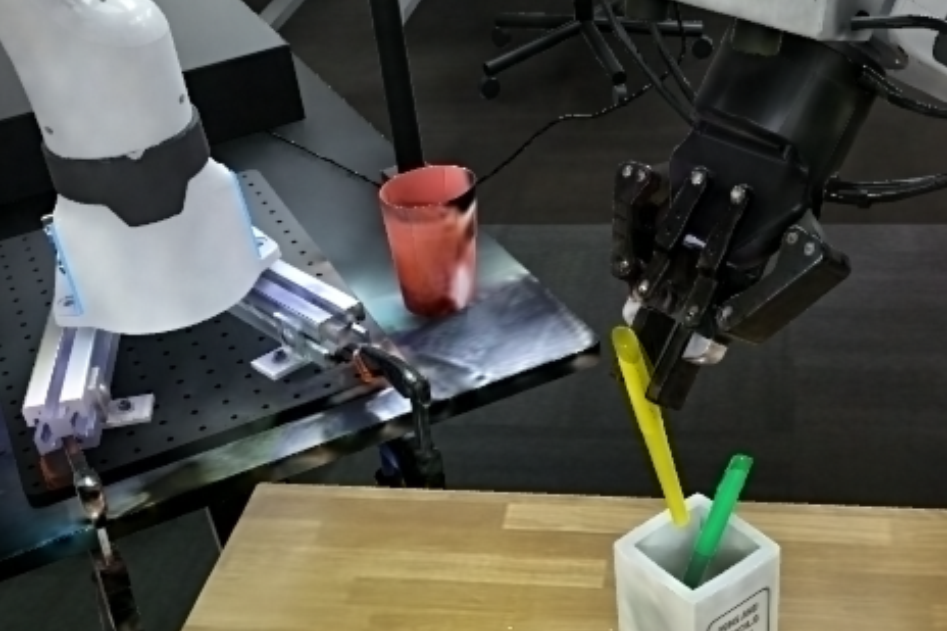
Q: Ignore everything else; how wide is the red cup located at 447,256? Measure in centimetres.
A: approximately 7.1cm
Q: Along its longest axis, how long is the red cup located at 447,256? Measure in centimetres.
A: approximately 12.9cm
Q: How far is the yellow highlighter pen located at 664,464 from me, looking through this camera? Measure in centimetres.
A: approximately 65.3cm
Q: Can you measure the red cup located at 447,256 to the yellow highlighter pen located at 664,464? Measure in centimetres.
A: approximately 47.5cm
